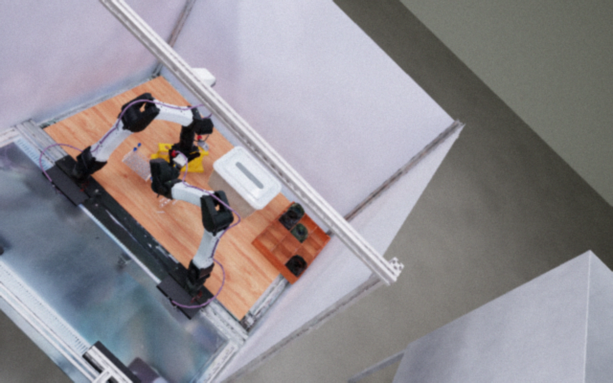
Looking through the camera, the white lidded storage box at 258,195 is about 2.3 m away.
From the viewpoint of this photo, the wooden compartment tray at 277,246 is 2.4 m away.
How much farther the spot at 325,147 is than the spot at 23,229 from the camera: 0.6 m.
